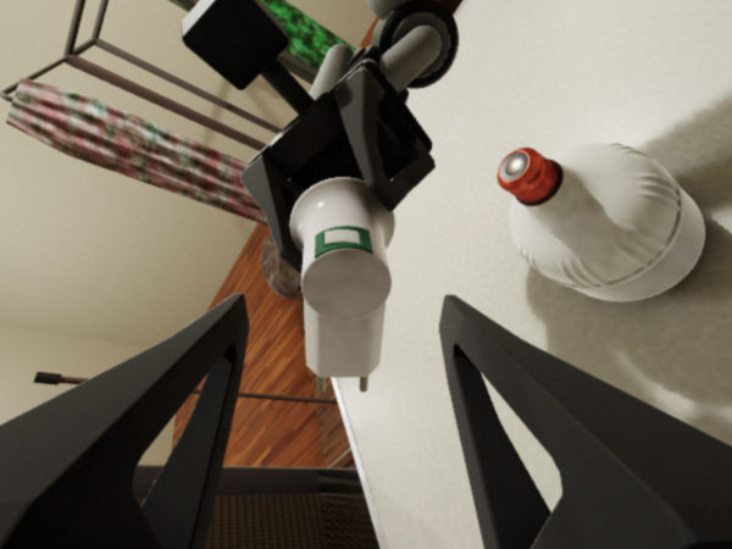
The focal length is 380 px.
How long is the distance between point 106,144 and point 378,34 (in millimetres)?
1139

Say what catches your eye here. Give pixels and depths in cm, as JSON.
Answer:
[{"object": "white bulb", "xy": [655, 233], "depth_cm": 22.7}, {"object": "white plug adapter", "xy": [342, 258], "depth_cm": 12.7}]

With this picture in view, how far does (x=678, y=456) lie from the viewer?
51mm

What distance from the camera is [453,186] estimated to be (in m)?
0.49

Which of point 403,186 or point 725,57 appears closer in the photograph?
point 403,186

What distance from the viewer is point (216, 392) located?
0.325ft

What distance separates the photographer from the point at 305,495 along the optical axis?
0.68 m

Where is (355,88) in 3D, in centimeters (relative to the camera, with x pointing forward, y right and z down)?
(17.7, -0.6, -9.0)

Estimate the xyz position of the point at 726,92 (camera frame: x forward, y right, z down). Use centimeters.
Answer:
(29.0, 26.5, -13.7)

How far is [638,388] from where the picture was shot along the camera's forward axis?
29.4 centimetres

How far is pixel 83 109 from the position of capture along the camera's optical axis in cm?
102.2

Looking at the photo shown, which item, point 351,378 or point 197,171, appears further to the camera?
point 197,171

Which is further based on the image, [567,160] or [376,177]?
[567,160]

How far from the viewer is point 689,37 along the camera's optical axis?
1.037 feet

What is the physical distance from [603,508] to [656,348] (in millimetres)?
295

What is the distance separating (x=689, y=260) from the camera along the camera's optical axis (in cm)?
25.7

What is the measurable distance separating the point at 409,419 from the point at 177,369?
0.42 meters

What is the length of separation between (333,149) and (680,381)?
27.8 cm
